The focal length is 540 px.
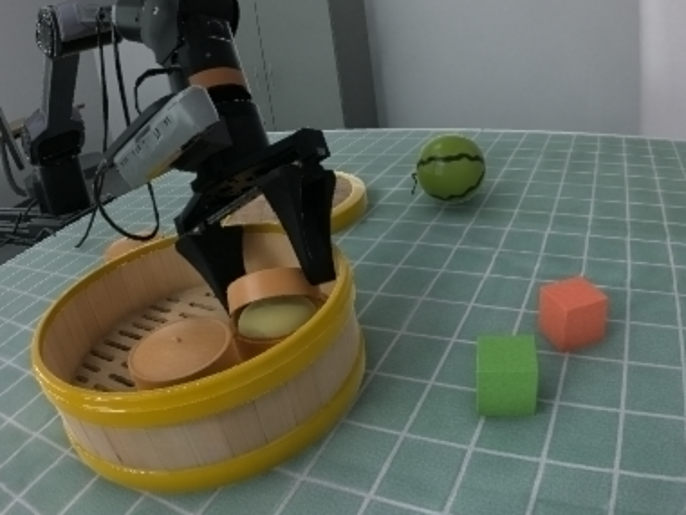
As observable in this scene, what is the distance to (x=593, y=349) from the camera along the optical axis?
326mm

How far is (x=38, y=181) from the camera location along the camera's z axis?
791 mm

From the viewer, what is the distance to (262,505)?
0.846ft

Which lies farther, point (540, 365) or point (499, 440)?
point (540, 365)

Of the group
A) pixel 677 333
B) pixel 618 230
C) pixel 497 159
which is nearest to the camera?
pixel 677 333

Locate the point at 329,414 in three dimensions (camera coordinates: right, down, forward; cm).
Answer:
(-0.8, 8.9, 30.0)

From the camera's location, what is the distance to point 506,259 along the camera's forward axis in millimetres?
455

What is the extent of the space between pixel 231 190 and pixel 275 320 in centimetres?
11.0

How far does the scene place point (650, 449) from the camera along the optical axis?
24.2cm

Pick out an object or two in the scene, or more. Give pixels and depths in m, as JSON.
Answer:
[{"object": "toy steamer lid", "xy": [284, 282], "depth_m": 0.328}, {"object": "green striped watermelon", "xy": [461, 163], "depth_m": 0.538}, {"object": "orange-red block", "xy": [585, 313], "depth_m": 0.319}, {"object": "green block", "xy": [495, 389], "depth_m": 0.281}]

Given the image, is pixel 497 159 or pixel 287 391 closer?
pixel 287 391

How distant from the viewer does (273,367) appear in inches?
10.33

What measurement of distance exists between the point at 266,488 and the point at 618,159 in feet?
2.031

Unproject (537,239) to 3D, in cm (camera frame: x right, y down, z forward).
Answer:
(17.9, -1.7, 48.0)

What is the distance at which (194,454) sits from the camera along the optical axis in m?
0.262

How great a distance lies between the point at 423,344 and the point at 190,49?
26.4 cm

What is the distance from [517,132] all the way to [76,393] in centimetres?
76.0

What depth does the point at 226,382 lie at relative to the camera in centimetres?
25.1
